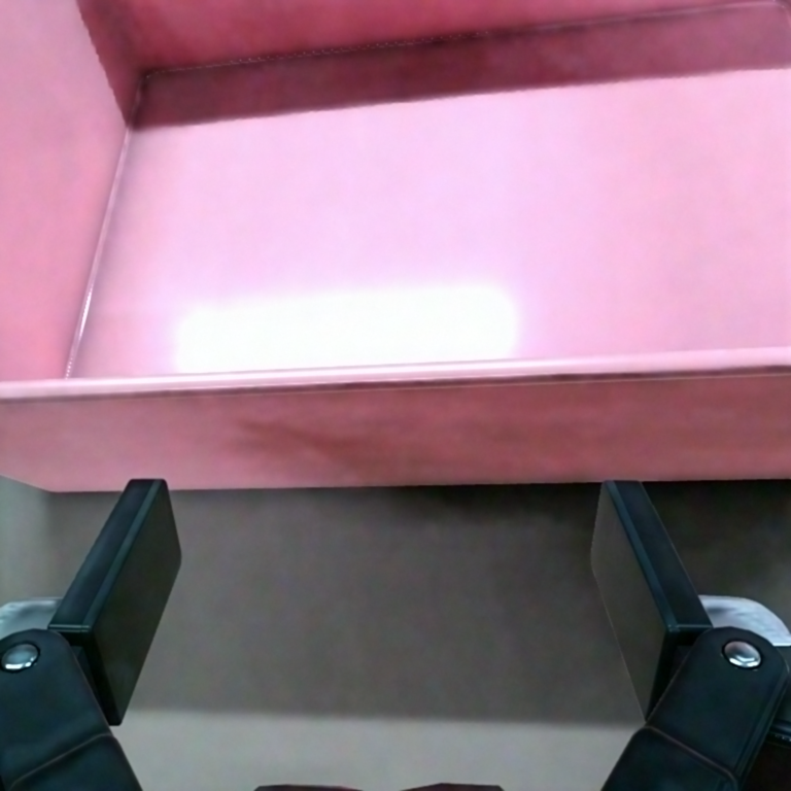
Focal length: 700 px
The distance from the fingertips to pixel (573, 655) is 4 inches.
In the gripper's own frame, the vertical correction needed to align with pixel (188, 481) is 2 inches down.
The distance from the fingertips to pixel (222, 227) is 7 inches.
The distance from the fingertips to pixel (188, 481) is 4 inches.
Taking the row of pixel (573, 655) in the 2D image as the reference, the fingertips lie above it.
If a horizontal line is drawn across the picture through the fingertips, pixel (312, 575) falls below it.
